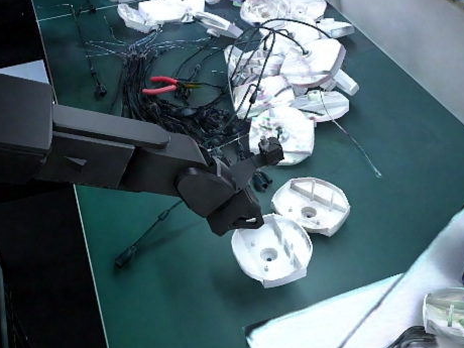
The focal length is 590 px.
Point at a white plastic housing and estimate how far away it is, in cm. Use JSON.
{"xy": [251, 247], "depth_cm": 83.2}
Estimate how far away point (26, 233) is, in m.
1.621
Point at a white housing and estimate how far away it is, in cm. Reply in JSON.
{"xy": [134, 23], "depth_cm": 136.0}
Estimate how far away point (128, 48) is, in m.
1.361
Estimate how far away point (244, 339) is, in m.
0.777
